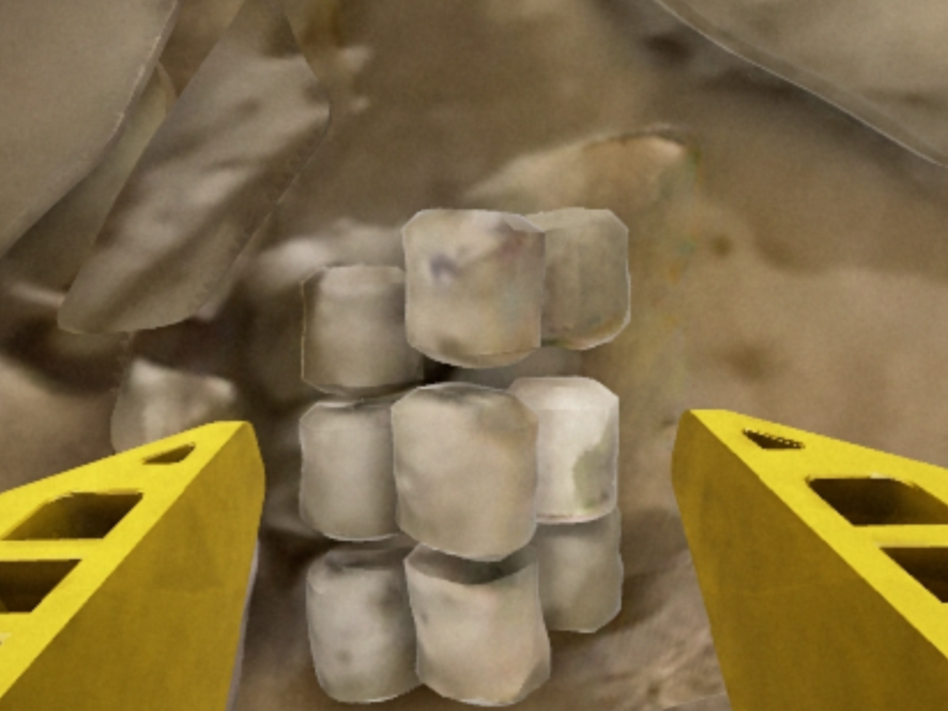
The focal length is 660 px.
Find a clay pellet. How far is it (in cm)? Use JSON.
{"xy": [454, 442], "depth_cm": 18.6}
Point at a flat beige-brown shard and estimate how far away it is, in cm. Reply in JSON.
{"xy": [37, 42], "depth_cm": 18.7}
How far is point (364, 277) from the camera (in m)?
0.211
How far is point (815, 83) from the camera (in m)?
0.242
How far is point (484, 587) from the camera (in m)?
0.194
